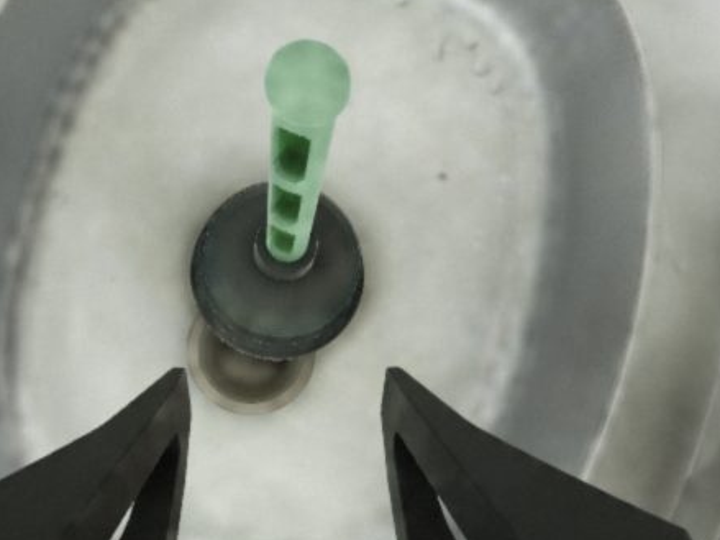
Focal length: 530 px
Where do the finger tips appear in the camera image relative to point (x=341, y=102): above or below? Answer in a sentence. The finger tips appear below point (x=341, y=102) in the camera image.
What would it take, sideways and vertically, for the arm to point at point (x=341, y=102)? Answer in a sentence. The alignment correction needed for point (x=341, y=102) in the tool frame is 0.014 metres right and 0.056 metres up.
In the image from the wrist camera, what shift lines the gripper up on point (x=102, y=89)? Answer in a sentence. Lining up the fingers on point (x=102, y=89) means moving them 0.108 metres left and 0.031 metres up.
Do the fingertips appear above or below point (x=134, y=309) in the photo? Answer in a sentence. The fingertips appear below point (x=134, y=309) in the photo.
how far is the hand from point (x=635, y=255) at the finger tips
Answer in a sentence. The straight-line distance between the gripper tips and point (x=635, y=255) is 0.178 metres.
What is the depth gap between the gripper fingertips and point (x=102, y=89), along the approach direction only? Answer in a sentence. Along the tool axis, point (x=102, y=89) sits beyond the tool tip by 0.213 metres.
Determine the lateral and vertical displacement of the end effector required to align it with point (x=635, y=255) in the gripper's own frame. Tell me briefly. Move 0.155 metres right and 0.016 metres down.
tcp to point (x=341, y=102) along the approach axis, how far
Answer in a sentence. Depth-wise, along the approach, point (x=341, y=102) lies in front of the fingers by 0.037 metres.
